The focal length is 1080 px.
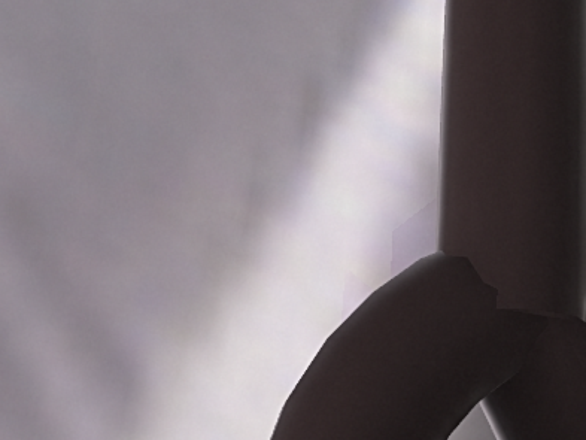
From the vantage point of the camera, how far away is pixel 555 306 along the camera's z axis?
0.270 feet

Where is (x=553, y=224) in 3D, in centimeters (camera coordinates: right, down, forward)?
(2.0, 0.0, 8.4)

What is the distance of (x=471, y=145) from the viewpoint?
8.7 centimetres

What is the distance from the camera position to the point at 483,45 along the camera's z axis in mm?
88

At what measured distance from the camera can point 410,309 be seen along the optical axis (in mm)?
81

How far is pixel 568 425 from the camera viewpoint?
0.276ft

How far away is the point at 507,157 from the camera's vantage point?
8.5 cm

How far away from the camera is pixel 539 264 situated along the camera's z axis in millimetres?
82

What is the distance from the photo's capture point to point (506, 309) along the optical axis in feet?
0.270

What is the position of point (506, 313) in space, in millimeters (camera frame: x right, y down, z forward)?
(16, 7, 82)

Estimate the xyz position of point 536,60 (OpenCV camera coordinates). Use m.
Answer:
(0.020, -0.013, 0.087)

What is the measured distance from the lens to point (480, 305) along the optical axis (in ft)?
0.268

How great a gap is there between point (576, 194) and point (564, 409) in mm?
17
